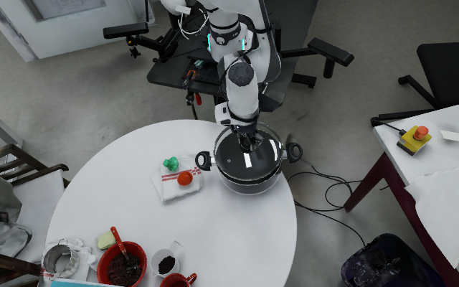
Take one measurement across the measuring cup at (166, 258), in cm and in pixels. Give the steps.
Real size ≈ 8.6 cm
Opposite edges: (152, 256), (178, 261)
Apparent size = √((178 - 152)² + (261 - 256)²) = 26 px
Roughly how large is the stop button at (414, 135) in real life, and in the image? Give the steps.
Real size ≈ 11.6 cm
Opposite edges: (401, 149), (424, 126)
Apparent size = √((424 - 401)² + (149 - 126)²) = 33 px
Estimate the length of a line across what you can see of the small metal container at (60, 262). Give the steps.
Real size ≈ 11.0 cm
Opposite edges: (50, 249), (70, 275)
Apparent size = √((70 - 50)² + (275 - 249)²) = 33 px
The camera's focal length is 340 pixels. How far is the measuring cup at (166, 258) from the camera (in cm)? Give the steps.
Depth = focal length × real size / apparent size = 340 × 8.6 / 26 = 112.5 cm
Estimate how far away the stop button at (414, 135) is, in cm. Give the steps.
Depth = focal length × real size / apparent size = 340 × 11.6 / 33 = 119.5 cm
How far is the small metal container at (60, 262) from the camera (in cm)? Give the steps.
Depth = focal length × real size / apparent size = 340 × 11.0 / 33 = 113.3 cm
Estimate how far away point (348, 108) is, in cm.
233.4
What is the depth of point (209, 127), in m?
1.429
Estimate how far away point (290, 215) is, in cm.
117.9
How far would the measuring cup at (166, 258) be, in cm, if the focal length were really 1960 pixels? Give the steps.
Depth = focal length × real size / apparent size = 1960 × 8.6 / 26 = 648.3 cm
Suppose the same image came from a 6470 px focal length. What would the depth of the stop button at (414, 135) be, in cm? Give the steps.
Depth = focal length × real size / apparent size = 6470 × 11.6 / 33 = 2274.3 cm
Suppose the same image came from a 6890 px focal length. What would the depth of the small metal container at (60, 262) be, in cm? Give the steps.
Depth = focal length × real size / apparent size = 6890 × 11.0 / 33 = 2296.7 cm
